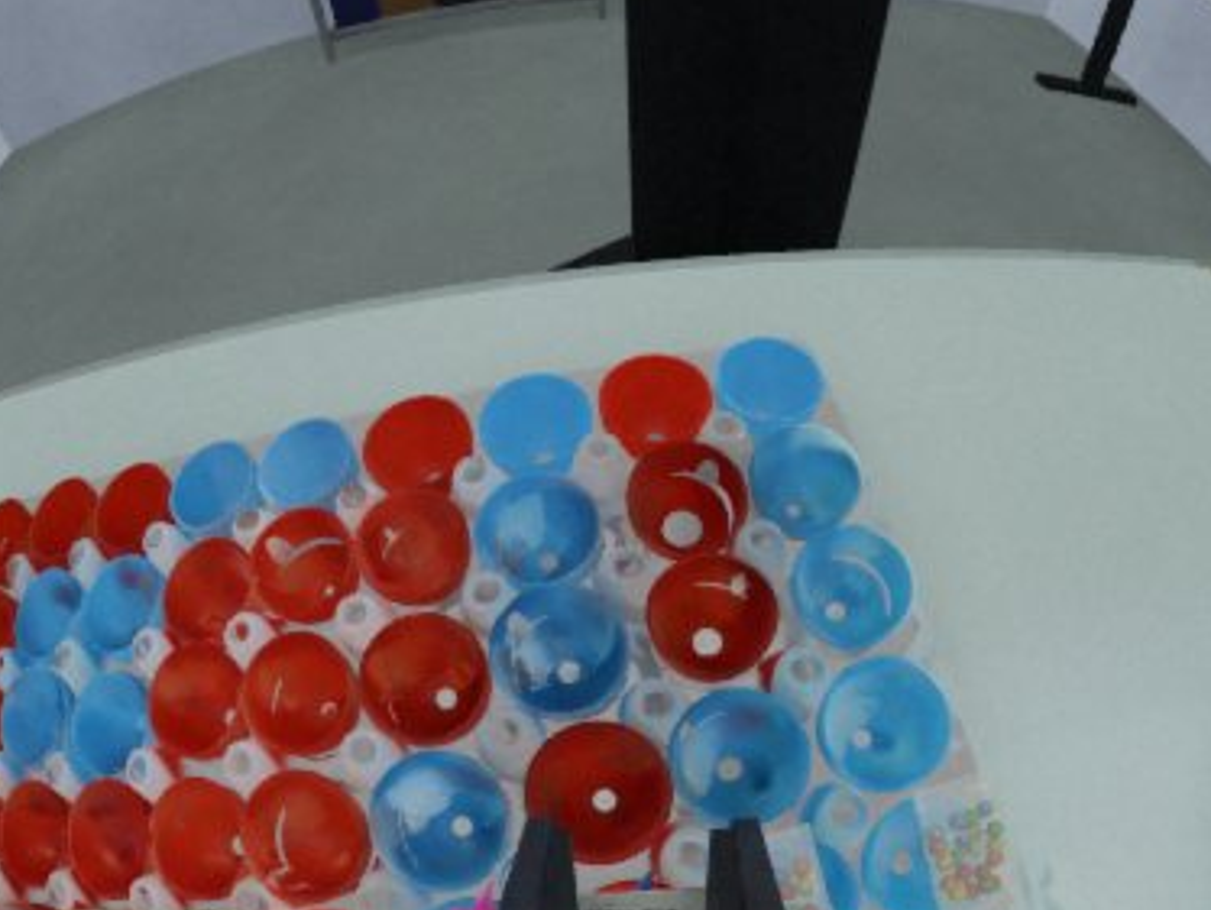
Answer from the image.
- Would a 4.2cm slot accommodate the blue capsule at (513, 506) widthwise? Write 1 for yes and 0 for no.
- 1
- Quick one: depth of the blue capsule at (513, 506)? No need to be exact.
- Around 17cm
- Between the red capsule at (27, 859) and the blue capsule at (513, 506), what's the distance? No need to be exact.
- Around 18cm
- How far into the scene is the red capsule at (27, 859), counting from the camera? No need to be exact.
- Around 11cm
